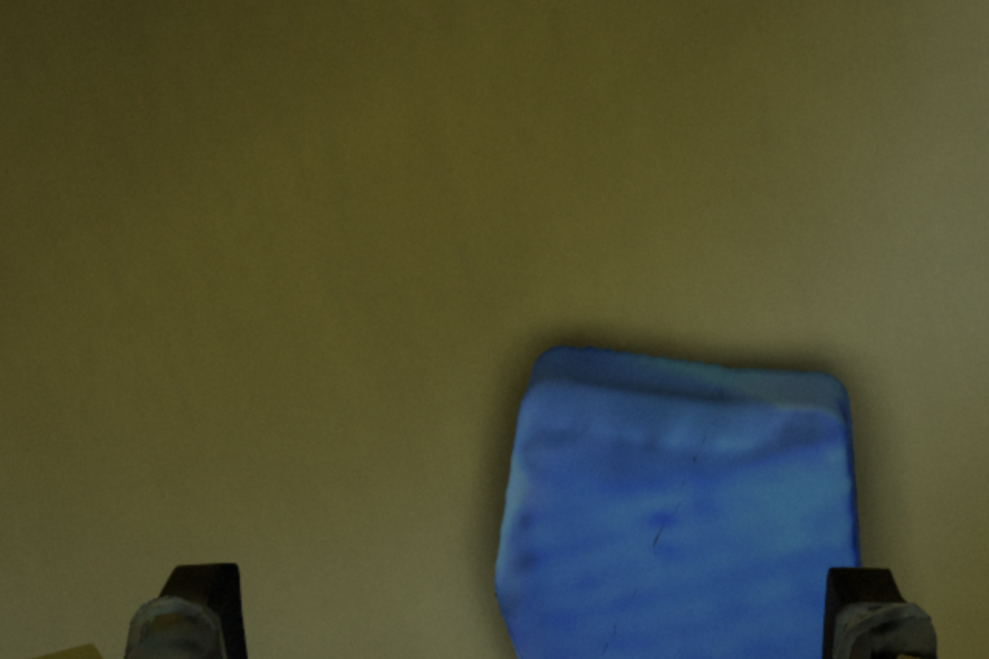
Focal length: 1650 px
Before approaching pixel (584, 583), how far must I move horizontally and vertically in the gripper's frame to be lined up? 0.3 in to the right, 1.2 in down.
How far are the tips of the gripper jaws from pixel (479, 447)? 3.5 in.
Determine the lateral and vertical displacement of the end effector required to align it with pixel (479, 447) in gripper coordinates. 0.4 in to the left, 0.4 in down.
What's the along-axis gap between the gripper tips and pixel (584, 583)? 3.0 in.
